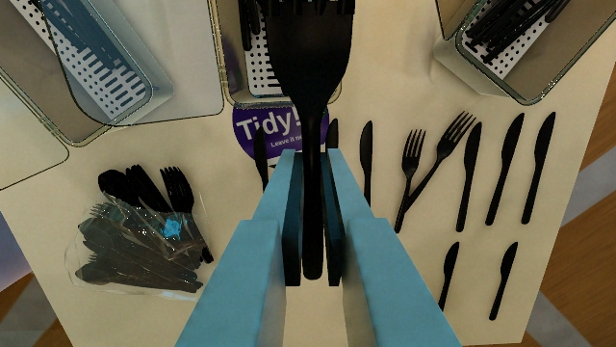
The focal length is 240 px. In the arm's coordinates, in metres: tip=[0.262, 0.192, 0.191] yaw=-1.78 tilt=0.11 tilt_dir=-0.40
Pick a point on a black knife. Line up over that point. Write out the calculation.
Black knife: at (260, 152)
Going straight down, the gripper lands at: (306, 113)
Error right in the image ≈ -0.061 m
Error up in the image ≈ -0.047 m
Image right, in the arm's axes = (cos(yaw), sin(yaw)) = (cos(-1.78), sin(-1.78)) = (-0.208, -0.978)
Image up, in the arm's axes = (-sin(yaw), cos(yaw)) = (0.978, -0.208)
Move = error right × image right + error up × image up = -0.061 × (-0.208, -0.978) + (-0.047) × (0.978, -0.208) = (-0.033, 0.069) m
New position = tip + move = (0.262, 0.192) + (-0.033, 0.069) = (0.229, 0.261) m
Length of the move = √((-0.033)² + 0.069²) = 0.076 m
Lined up to begin with (within 0.02 m)? 0.076 ≥ 0.02, so no
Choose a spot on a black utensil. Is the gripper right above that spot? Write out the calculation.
Black utensil: at (478, 37)
Going straight down, the gripper lands at: (306, 113)
Error right in the image ≈ 0.187 m
Error up in the image ≈ 0.077 m
Image right, in the arm's axes = (cos(yaw), sin(yaw)) = (cos(-1.78), sin(-1.78)) = (-0.208, -0.978)
Image up, in the arm's axes = (-sin(yaw), cos(yaw)) = (0.978, -0.208)
Move = error right × image right + error up × image up = 0.187 × (-0.208, -0.978) + 0.077 × (0.978, -0.208) = (0.036, -0.199) m
New position = tip + move = (0.262, 0.192) + (0.036, -0.199) = (0.298, -0.007) m
Length of the move = √(0.036² + (-0.199)²) = 0.202 m
Lined up (within 0.02 m)? 0.202 ≥ 0.02, so no
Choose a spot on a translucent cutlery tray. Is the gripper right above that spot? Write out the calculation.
Translucent cutlery tray: at (558, 37)
Going straight down, the gripper lands at: (306, 113)
Error right in the image ≈ 0.256 m
Error up in the image ≈ 0.071 m
Image right, in the arm's axes = (cos(yaw), sin(yaw)) = (cos(-1.78), sin(-1.78)) = (-0.208, -0.978)
Image up, in the arm's axes = (-sin(yaw), cos(yaw)) = (0.978, -0.208)
Move = error right × image right + error up × image up = 0.256 × (-0.208, -0.978) + 0.071 × (0.978, -0.208) = (0.016, -0.265) m
New position = tip + move = (0.262, 0.192) + (0.016, -0.265) = (0.278, -0.073) m
Length of the move = √(0.016² + (-0.265)²) = 0.265 m
Lined up (within 0.02 m)? 0.265 ≥ 0.02, so no
